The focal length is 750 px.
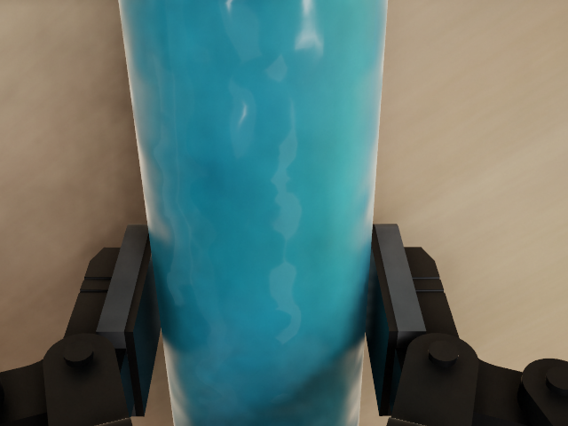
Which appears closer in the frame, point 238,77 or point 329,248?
point 238,77

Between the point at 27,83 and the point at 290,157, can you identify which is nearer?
the point at 290,157

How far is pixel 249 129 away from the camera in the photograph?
11.6 cm

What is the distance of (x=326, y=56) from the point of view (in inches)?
4.43

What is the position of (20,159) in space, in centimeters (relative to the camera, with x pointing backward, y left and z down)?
(-19.5, 6.9, -1.4)

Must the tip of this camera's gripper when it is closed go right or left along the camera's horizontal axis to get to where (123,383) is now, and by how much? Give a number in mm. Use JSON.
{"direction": "left", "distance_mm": 24}

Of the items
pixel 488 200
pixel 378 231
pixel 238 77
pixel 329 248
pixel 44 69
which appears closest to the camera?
pixel 238 77

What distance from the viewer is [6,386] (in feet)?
0.415

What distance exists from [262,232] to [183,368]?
4.3 centimetres

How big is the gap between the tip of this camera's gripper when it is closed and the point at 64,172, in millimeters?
66

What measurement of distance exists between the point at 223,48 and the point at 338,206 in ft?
0.118

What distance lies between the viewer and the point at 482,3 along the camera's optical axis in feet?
0.570

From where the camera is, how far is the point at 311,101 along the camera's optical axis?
0.378 feet

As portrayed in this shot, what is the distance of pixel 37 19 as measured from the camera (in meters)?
0.174

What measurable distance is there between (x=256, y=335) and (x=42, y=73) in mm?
89

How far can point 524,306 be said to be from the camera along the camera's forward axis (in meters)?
0.224

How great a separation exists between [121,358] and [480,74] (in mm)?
110

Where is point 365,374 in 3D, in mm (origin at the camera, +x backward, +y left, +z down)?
(-239, -26, 52)

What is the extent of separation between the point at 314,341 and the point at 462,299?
0.302ft

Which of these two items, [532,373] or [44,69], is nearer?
[532,373]

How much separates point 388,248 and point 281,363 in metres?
0.032

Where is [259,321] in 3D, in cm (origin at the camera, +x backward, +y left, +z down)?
(-13.7, 0.4, 2.0)

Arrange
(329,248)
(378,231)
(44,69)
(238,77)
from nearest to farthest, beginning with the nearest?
(238,77) < (329,248) < (378,231) < (44,69)

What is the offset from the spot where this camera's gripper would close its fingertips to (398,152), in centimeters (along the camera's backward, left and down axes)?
(-2.9, -3.4, -2.8)

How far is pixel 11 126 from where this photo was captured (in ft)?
0.622

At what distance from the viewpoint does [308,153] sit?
120 mm

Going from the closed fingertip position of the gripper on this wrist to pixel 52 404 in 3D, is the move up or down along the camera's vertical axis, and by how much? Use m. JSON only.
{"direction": "down", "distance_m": 0.017}
